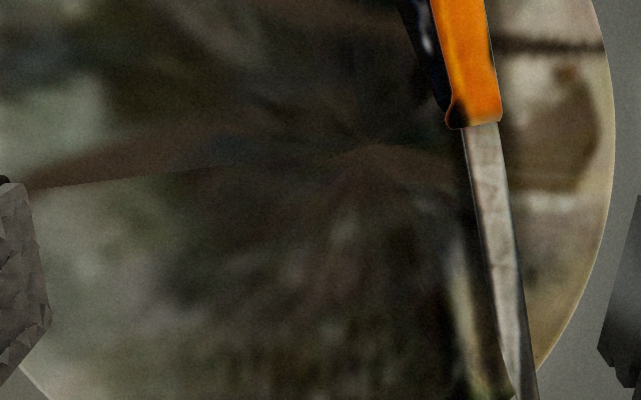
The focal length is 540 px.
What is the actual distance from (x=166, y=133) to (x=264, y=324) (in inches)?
2.33

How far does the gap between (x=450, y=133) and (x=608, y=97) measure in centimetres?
7.7

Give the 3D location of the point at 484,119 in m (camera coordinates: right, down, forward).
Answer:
(0.051, -0.025, 0.167)

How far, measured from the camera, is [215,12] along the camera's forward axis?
142 millimetres

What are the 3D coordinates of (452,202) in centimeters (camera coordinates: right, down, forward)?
(4.4, 0.1, 17.7)

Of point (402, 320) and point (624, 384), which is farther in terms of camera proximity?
point (402, 320)

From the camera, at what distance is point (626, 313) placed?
7.0 centimetres

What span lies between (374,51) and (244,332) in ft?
0.299

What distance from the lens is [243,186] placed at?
14.7 cm

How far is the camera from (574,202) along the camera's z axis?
0.659ft

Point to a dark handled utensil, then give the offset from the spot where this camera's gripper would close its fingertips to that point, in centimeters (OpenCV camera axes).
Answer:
(418, 33), offset (2.9, -6.2, 9.5)

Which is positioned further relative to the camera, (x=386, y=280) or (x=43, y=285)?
(x=386, y=280)

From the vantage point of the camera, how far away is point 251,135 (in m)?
0.147

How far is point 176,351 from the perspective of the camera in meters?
0.141

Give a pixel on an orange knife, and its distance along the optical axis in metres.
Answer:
(506, 299), 0.173 metres

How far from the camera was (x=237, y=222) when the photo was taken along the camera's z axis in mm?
147

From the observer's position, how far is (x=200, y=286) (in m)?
0.143

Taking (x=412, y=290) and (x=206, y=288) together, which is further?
(x=412, y=290)

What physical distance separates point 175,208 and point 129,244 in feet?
0.048
